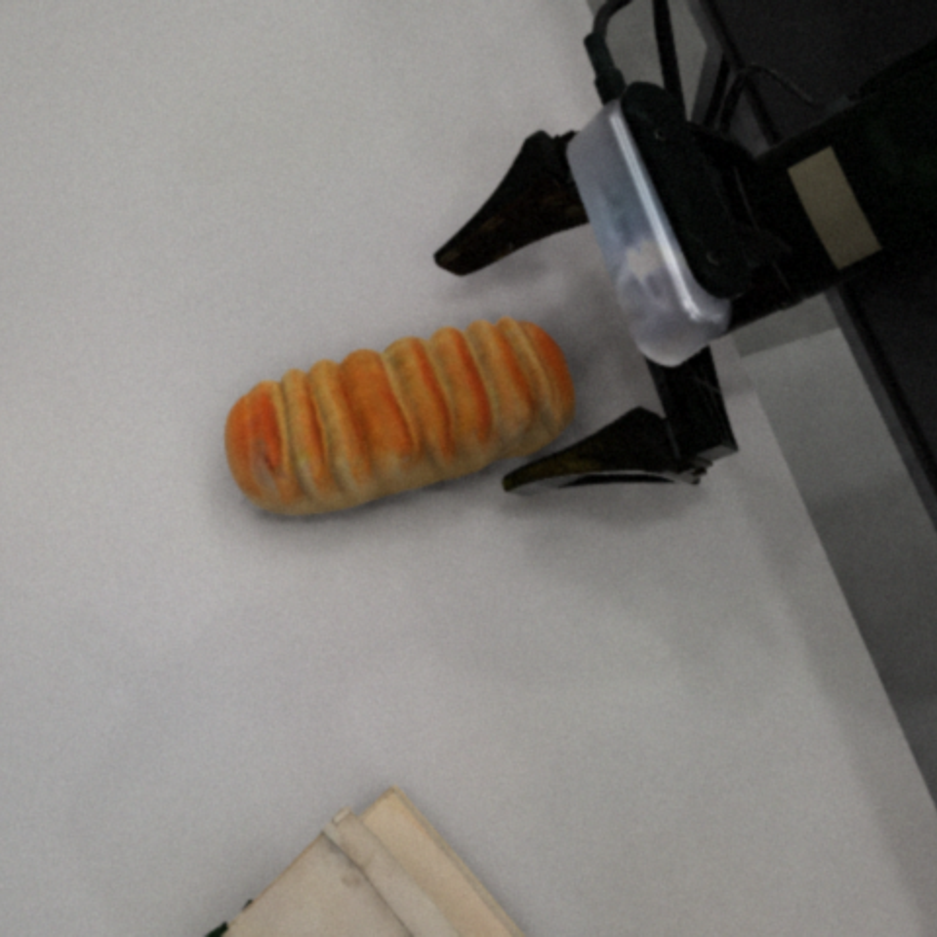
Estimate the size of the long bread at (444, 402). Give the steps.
True size ≈ 15.1 cm
Opposite edges: (228, 463), (567, 369)
Size in pixels = √((567 − 228)² + (463 − 369)²) = 352 px
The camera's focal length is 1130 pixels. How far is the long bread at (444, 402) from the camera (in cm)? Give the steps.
Distance = focal length × true size / size in pixels = 1130 × 15.1 / 352 = 48.5 cm
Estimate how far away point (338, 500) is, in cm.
48.7
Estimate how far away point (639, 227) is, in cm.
35.5
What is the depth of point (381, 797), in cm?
46.0
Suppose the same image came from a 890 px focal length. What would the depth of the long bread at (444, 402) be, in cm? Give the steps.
Distance = focal length × true size / size in pixels = 890 × 15.1 / 352 = 38.2 cm
